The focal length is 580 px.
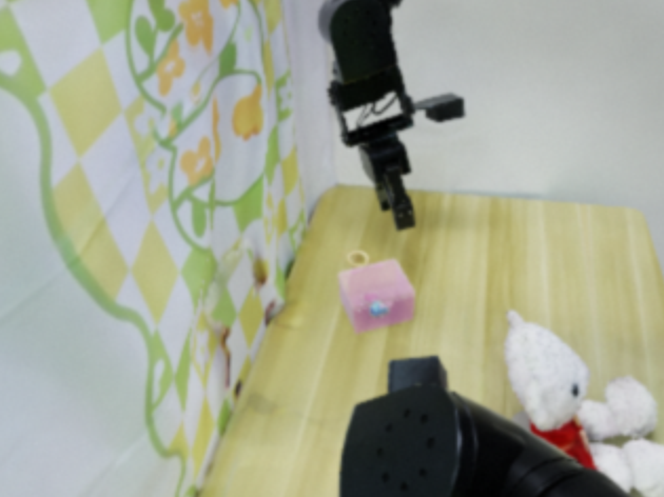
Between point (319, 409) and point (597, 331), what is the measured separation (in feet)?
1.379

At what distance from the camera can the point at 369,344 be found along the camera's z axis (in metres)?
0.889

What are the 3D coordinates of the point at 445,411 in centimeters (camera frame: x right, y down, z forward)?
(5.8, 8.4, 31.3)

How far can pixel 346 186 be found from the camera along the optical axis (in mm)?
1199

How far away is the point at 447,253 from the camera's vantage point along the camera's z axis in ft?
3.377

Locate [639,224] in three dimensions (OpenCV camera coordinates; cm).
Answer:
(52.9, -4.5, 106.0)

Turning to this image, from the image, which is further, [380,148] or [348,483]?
[380,148]

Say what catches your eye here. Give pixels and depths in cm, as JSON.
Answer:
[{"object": "white teddy bear", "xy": [561, 380], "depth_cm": 61.5}, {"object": "clear pink box", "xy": [391, 287], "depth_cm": 88.8}]

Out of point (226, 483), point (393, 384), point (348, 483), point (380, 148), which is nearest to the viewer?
point (348, 483)

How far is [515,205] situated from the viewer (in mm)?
1119

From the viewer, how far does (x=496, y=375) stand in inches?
33.01

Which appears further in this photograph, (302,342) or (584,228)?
(584,228)

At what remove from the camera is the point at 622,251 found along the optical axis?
1011 mm

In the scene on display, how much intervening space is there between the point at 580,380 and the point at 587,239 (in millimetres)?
469

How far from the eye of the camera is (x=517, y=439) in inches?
12.98

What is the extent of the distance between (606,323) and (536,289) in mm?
106

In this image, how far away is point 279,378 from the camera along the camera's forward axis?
0.850 metres

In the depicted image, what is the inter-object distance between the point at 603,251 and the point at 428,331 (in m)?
0.346
